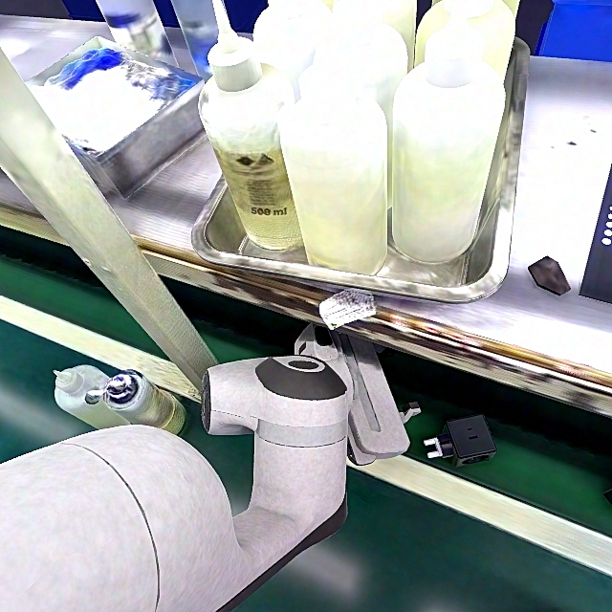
<question>Range to the cream upright post at (25, 131)? (in inches) No need to be exact. Number only.</question>
<answer>13</answer>
<question>Range to the cylindrical container at (123, 400)? (in inches) No need to be exact. Number only.</question>
<answer>25</answer>
<question>Range to the squeeze bottle at (318, 161)? (in inches) No need to be exact. Number only.</question>
<answer>11</answer>
<question>Range to the surface at (488, 281)? (in inches) No need to be exact. Number only.</question>
<answer>13</answer>
<question>Range to the black socket cube at (466, 448)? (in inches) No need to be exact. Number only.</question>
<answer>25</answer>
